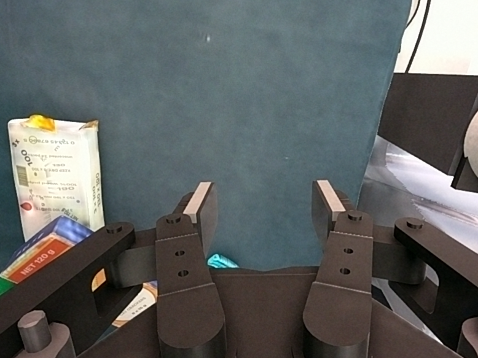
Lateral offset direction of pixel (x=50, y=202) relative to the TCP: left or right? Tell me briefly.

Looks like left.

From the camera's perspective on the wrist, up or down to point at pixel (x=52, y=217)? Tell me briefly.

Down, in the image.

With 0.4 m more along my pointing direction, would I still be short of pixel (x=50, y=202)? Reply YES or NO.

NO.

